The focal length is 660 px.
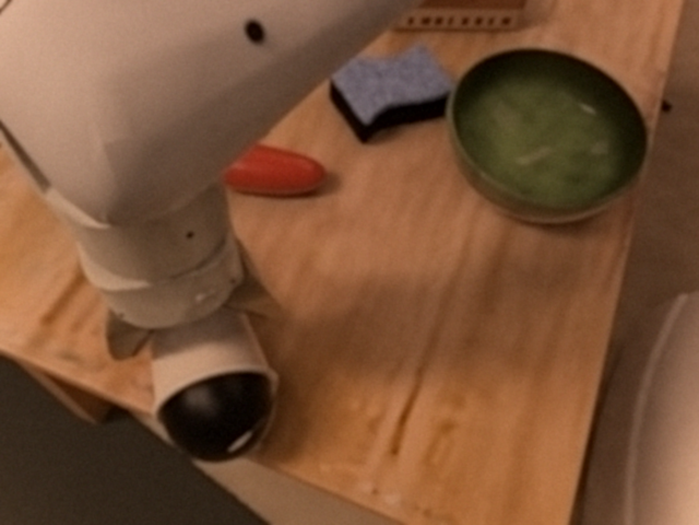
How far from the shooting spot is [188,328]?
47.7 cm

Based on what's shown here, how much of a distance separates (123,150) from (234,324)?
295 millimetres

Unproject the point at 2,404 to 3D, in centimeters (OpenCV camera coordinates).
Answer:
(-50.9, 20.7, 96.3)

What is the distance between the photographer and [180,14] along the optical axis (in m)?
0.22

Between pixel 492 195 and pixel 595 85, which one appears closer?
pixel 492 195

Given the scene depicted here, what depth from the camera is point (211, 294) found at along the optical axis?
35.6 cm

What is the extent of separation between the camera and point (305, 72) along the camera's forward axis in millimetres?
251

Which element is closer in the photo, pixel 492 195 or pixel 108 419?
pixel 492 195

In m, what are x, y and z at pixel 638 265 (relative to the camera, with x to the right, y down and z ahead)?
(0.512, 0.005, 1.163)

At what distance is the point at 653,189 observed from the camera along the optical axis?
1244mm

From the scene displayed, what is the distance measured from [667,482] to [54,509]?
79.1 cm

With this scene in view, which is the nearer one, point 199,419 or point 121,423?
point 199,419

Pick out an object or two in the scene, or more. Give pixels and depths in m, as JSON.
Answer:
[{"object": "green bowl", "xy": [502, 121], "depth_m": 0.667}]

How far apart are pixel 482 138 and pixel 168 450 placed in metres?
0.63

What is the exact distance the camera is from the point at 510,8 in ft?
2.39

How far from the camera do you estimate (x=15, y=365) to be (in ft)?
3.25

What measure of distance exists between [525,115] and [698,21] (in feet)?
3.52

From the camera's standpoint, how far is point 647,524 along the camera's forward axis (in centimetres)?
76.9
